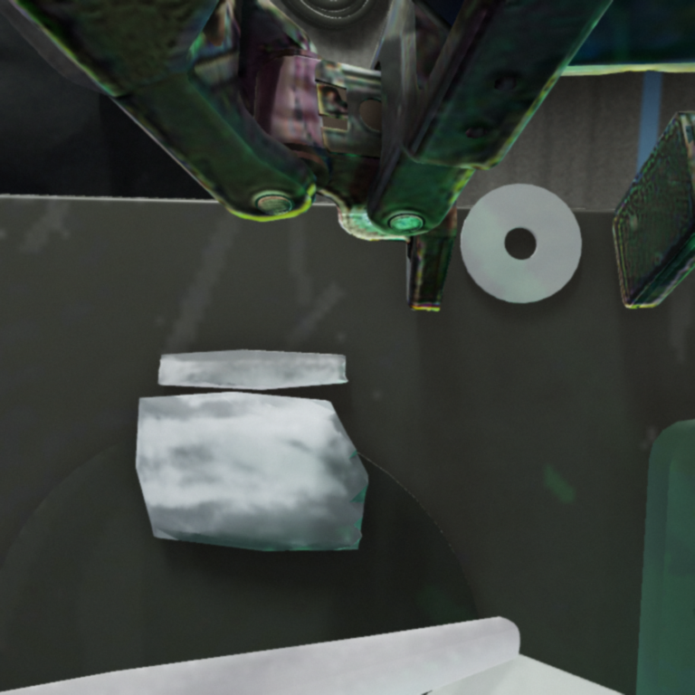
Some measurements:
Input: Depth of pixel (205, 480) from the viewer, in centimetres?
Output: 16.8
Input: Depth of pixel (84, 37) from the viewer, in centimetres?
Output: 8.5
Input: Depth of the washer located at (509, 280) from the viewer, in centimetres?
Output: 17.3
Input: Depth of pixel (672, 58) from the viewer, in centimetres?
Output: 9.3
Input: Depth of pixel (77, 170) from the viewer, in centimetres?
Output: 73.4
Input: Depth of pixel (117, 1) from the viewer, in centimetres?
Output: 8.0
